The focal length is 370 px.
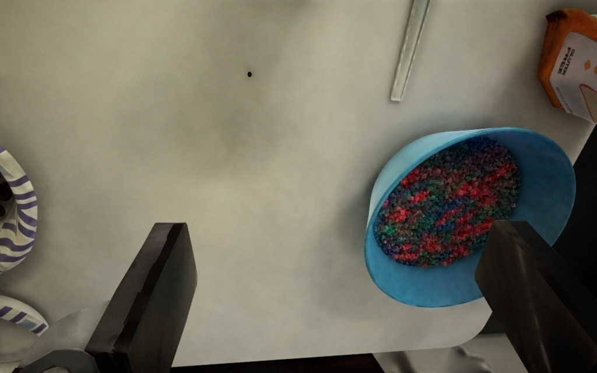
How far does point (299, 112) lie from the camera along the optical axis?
0.29 m

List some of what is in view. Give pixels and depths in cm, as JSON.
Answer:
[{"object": "blue bowl", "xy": [546, 164], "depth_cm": 29.1}, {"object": "plastic knife", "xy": [419, 18], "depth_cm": 26.6}]

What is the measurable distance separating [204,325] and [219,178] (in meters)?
0.18

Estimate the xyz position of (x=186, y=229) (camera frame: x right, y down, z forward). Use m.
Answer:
(-0.028, 0.011, 0.091)

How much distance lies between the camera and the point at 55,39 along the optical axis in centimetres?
23.7

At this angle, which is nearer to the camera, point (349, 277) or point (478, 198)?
point (478, 198)

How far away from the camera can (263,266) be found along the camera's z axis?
363 mm

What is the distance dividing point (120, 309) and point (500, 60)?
0.33 meters

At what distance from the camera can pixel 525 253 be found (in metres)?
0.08

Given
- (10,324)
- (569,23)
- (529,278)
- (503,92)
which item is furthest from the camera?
(10,324)

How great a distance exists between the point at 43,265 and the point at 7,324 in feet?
0.26

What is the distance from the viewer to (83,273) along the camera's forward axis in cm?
33.1

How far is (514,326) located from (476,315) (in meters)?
0.44

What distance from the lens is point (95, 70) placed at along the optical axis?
0.25 m

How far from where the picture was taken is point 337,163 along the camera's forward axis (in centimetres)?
31.8

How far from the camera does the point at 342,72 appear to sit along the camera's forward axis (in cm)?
27.9

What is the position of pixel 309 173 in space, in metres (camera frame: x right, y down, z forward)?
(0.010, -0.011, 0.319)

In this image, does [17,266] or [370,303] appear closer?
[17,266]
